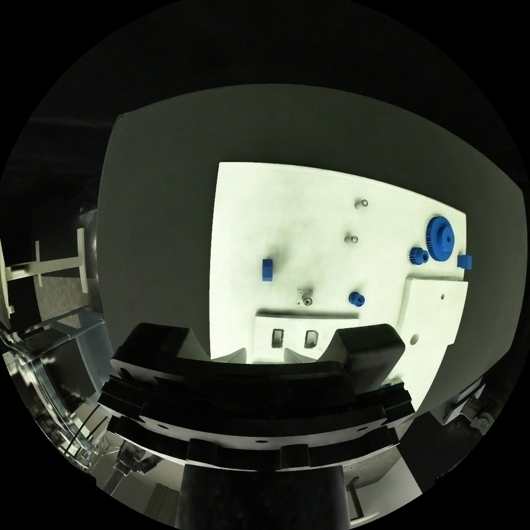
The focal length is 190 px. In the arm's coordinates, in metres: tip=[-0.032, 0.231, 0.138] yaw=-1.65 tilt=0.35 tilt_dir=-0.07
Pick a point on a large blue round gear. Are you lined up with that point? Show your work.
Large blue round gear: pixel (444, 245)
Where the gripper would land: (265, 331)
Gap right in the picture ≈ 0.231 m
Gap up in the picture ≈ 0.098 m
Picture right, in the arm's axes = (cos(yaw), sin(yaw)) = (cos(-1.65), sin(-1.65)) = (-0.079, -0.997)
Picture up, in the arm's axes = (-sin(yaw), cos(yaw)) = (0.997, -0.079)
Move = gap right × picture right + gap up × picture up = 0.231 × (-0.079, -0.997) + 0.098 × (0.997, -0.079) = (0.079, -0.238) m
New position = tip + move = (-0.032, 0.231) + (0.079, -0.238) = (0.047, -0.007) m
Distance to move = √(0.079² + (-0.238)²) = 0.251 m
Lined up (within 0.02 m)? 0.251 ≥ 0.02, so no
